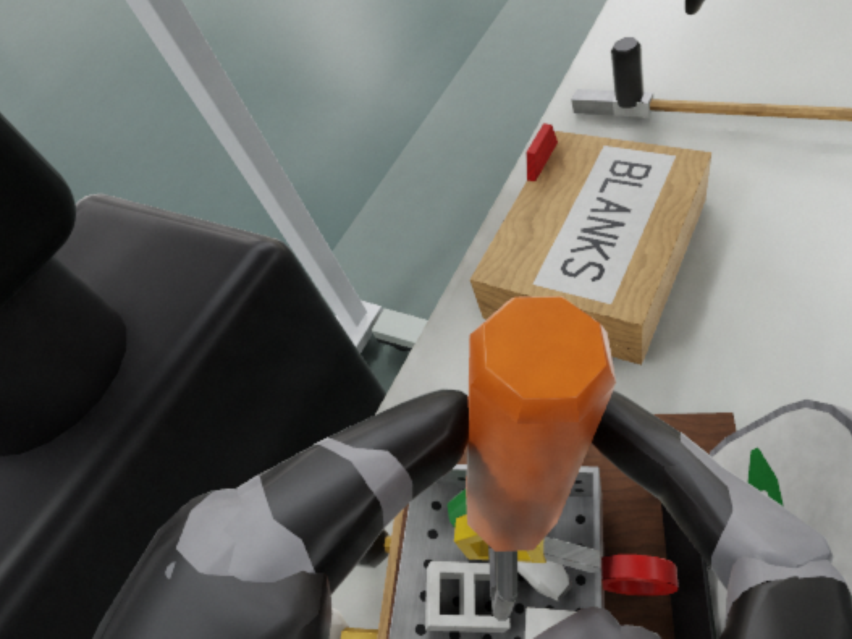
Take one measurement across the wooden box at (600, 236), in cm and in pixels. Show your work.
Physical span ≈ 12.0 cm
Opposite edges: (514, 203), (678, 267)
Span in pixels = √((678 − 514)² + (267 − 203)²) = 176 px
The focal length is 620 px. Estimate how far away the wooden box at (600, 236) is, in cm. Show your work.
Distance = focal length × physical span ÷ span in pixels = 620 × 12.0 ÷ 176 = 42.3 cm
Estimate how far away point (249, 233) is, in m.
0.574
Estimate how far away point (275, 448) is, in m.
0.610
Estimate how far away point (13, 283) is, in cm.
40.2
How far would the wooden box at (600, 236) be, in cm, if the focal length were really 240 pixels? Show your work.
Distance = focal length × physical span ÷ span in pixels = 240 × 12.0 ÷ 176 = 16.4 cm
